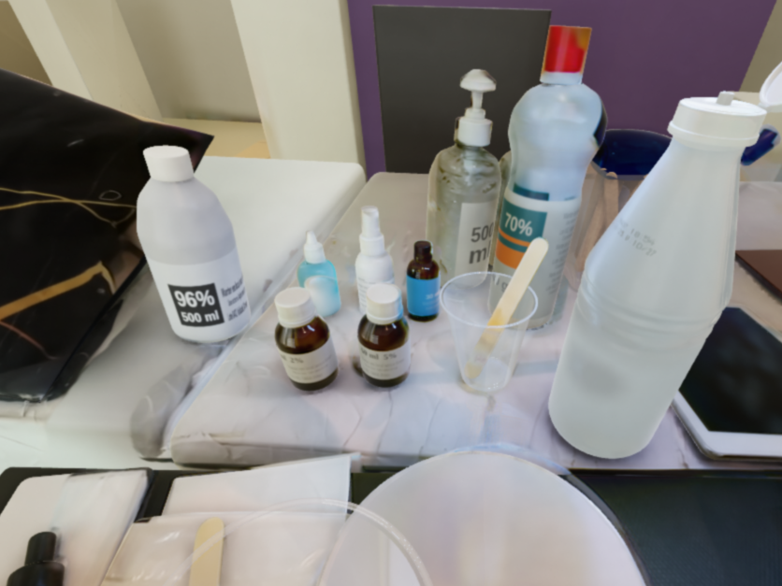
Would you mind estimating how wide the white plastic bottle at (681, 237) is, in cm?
7.6 centimeters
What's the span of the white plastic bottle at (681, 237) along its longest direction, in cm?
19.8 centimeters
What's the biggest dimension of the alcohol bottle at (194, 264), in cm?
14.5 centimeters
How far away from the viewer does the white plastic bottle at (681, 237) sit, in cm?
19.6 centimeters
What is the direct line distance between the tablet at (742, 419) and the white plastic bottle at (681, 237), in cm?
19.8 centimeters
